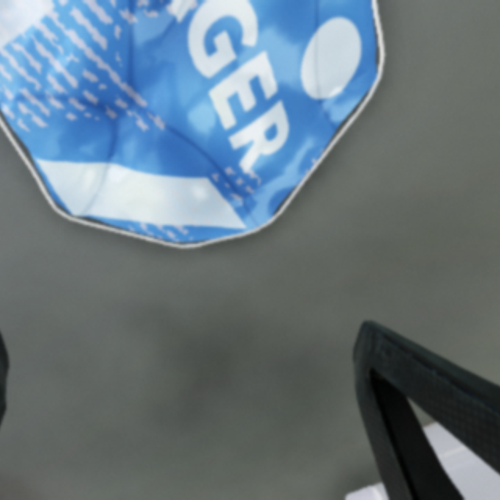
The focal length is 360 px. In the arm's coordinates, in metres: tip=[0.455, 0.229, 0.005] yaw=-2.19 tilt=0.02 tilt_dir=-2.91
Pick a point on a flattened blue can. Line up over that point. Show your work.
Flattened blue can: pixel (266, 89)
Where the gripper would land: (180, 249)
Gap right in the image: about 0.024 m
Gap up in the image: about 0.060 m
Image right, in the arm's axes = (cos(yaw), sin(yaw)) = (cos(-2.19), sin(-2.19)) = (-0.580, -0.814)
Image up, in the arm's axes = (-sin(yaw), cos(yaw)) = (0.814, -0.580)
Move = gap right * image right + gap up * image up = 0.024 * (-0.580, -0.814) + 0.060 * (0.814, -0.580) = (0.035, -0.054) m
Goal = tip + move = (0.455, 0.229) + (0.035, -0.054) = (0.490, 0.175) m
Distance to move = sqrt(0.035^2 + (-0.054)^2) = 0.064 m
Lined up already (within 0.02 m)? 0.064 >= 0.02, so no
